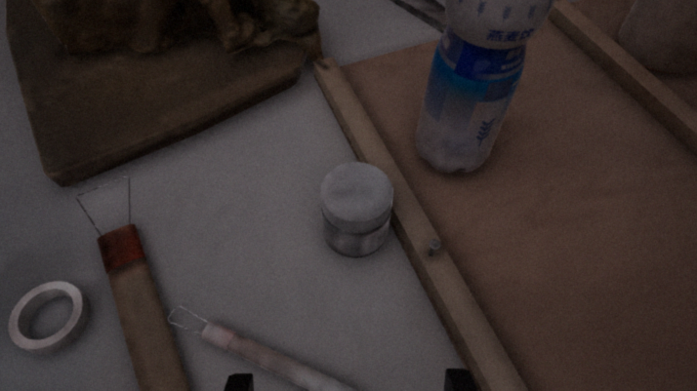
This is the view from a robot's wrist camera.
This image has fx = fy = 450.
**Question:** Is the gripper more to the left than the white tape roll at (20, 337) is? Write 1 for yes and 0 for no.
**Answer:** 0

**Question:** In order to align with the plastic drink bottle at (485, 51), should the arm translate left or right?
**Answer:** For alignment with the plastic drink bottle at (485, 51), the direction of travel is right.

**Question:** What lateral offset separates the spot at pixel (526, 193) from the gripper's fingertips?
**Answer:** Taken left-right from the claw, the spot at pixel (526, 193) is located 15.0 centimeters to the right.

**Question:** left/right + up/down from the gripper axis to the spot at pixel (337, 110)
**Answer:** The in-plane displacement from the gripper axis to the spot at pixel (337, 110) amounts to 0.4 centimeters to the left and 6.0 centimeters up.

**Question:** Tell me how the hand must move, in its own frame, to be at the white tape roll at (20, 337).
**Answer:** In the end effector's own frame, reaching the white tape roll at (20, 337) takes a move of 20.6 centimeters to the left, 5.9 centimeters down and 11.2 centimeters forward.

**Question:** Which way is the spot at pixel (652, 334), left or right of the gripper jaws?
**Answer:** To center on the spot at pixel (652, 334), the arm must translate right.

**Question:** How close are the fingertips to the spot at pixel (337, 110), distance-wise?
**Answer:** The distance separating the spot at pixel (337, 110) from the fingertips is 27.6 centimeters.

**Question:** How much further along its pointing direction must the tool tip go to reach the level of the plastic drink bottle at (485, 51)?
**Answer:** Moving straight along its axis, the tool tip reaches the level of the plastic drink bottle at (485, 51) after 14.8 centimeters.

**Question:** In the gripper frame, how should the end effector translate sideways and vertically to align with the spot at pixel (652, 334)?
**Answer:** Aligning the claw with the spot at pixel (652, 334) in the end effector's frame takes 20.7 centimeters to the right and 6.8 centimeters down.

